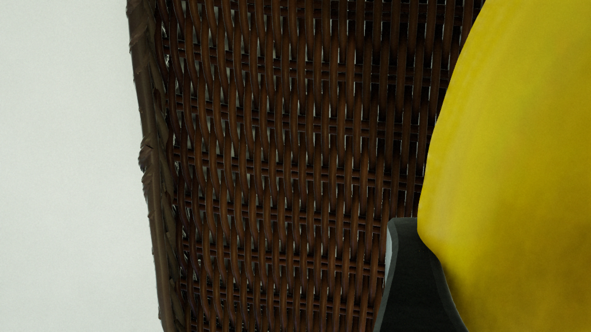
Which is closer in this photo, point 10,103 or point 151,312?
point 10,103

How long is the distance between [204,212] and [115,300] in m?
0.175

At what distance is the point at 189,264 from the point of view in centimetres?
24.4

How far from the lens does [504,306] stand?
0.291ft

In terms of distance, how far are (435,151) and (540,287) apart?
27 millimetres

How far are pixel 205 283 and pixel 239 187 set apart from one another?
4.8 centimetres

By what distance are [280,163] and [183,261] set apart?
6.2cm

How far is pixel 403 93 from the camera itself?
0.199 meters

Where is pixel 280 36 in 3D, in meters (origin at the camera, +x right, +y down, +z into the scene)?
(-0.005, -0.045, 0.200)

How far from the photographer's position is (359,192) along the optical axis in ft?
0.710

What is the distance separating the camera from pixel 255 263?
0.243 m

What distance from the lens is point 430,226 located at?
3.90 inches

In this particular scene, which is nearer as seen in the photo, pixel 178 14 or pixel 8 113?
pixel 178 14

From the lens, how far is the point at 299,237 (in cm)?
23.1

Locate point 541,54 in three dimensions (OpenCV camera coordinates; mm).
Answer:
(32, -15, 76)

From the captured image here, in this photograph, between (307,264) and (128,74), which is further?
(128,74)

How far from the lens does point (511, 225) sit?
8.3cm

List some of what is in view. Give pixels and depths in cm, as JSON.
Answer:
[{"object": "dark brown basket", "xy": [182, 287], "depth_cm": 24.9}]
